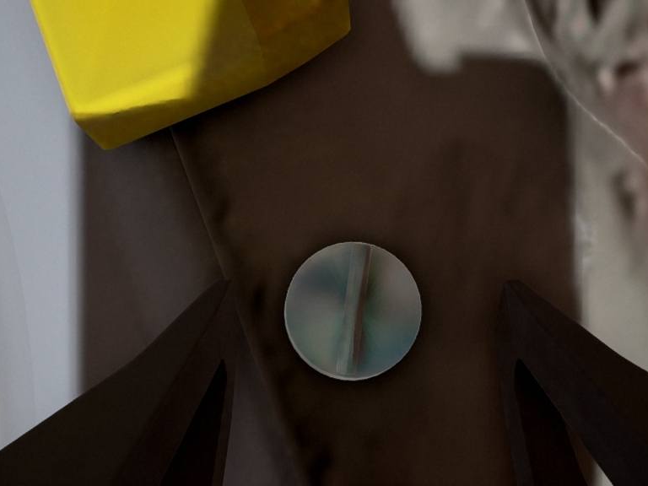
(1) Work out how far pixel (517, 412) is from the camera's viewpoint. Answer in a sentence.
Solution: It's 4.5 in away.
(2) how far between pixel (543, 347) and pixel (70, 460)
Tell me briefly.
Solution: Looks like 2.6 in.
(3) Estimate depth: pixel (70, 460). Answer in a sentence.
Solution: The depth is 2.7 in.
